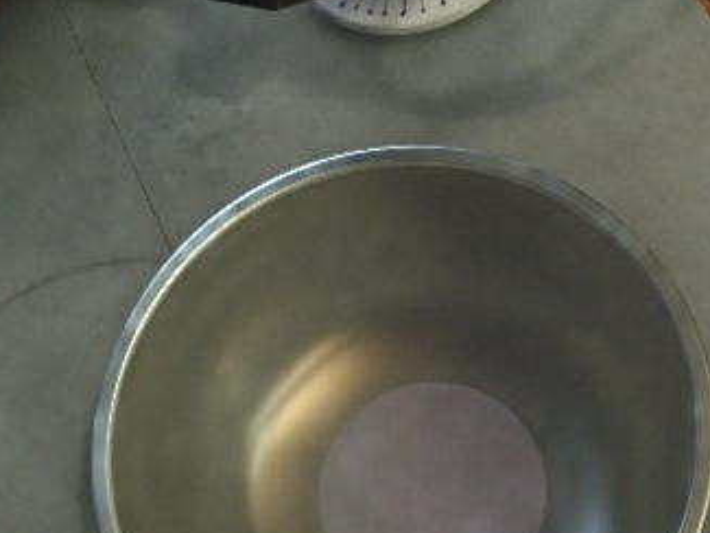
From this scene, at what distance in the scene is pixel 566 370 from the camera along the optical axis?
0.575m

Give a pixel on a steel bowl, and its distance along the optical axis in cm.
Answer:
[280,442], 59.2 cm

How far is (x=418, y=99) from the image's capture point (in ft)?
2.104

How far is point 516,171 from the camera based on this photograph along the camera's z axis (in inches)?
21.04

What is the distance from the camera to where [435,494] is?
0.577 meters

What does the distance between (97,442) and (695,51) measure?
268 millimetres

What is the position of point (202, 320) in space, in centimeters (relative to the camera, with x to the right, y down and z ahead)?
(-5.3, 1.9, 56.9)

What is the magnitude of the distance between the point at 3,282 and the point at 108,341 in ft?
0.182

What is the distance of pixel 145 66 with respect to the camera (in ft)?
2.217

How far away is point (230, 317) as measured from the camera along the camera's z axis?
1.891ft

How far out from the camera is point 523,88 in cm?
63.3

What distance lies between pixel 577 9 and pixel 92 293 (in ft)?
0.716

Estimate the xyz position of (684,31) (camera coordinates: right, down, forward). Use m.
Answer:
(0.123, -0.088, 0.627)

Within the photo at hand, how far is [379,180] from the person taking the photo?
0.556 metres
